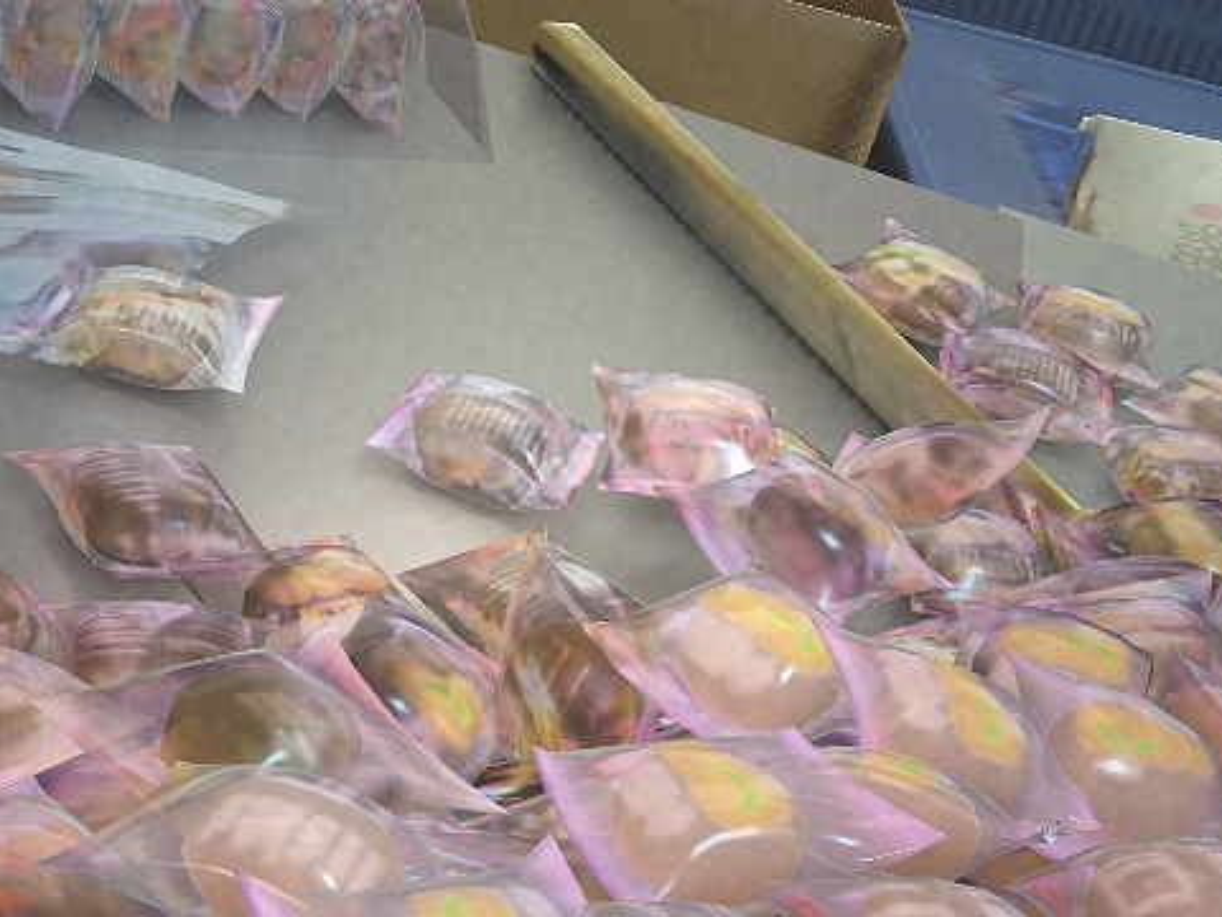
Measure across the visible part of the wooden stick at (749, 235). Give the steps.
True size: about 3.1 cm
Edges: (725, 261), (771, 213)
Apparent size = sqrt((771 - 725)^2 + (261 - 213)^2) = 66 px
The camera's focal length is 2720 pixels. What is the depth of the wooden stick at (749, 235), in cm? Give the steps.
Distance = focal length * true size / apparent size = 2720 * 3.1 / 66 = 127.8 cm
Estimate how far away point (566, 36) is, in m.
1.44
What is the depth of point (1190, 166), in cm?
208.1
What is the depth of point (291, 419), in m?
1.07
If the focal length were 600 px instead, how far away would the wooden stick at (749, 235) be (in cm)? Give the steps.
Distance = focal length * true size / apparent size = 600 * 3.1 / 66 = 28.2 cm
